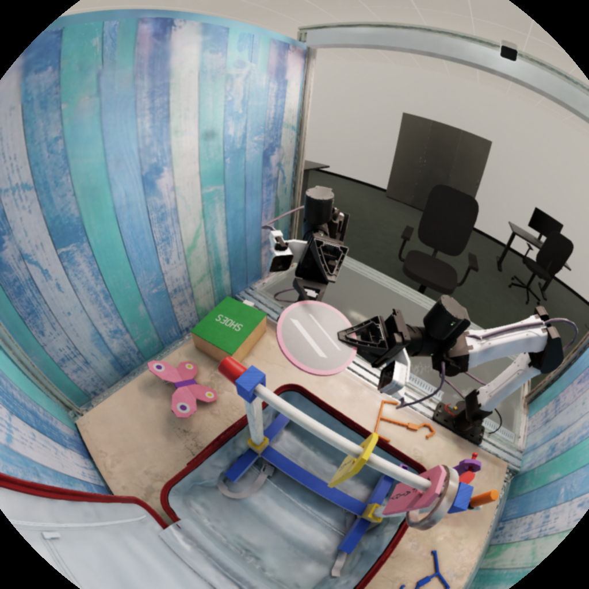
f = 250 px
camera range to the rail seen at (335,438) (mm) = 247
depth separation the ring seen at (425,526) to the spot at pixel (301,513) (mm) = 239
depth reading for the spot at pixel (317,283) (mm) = 492
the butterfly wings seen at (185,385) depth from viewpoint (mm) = 599
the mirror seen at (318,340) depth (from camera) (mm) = 367
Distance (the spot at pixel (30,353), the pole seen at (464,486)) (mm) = 875
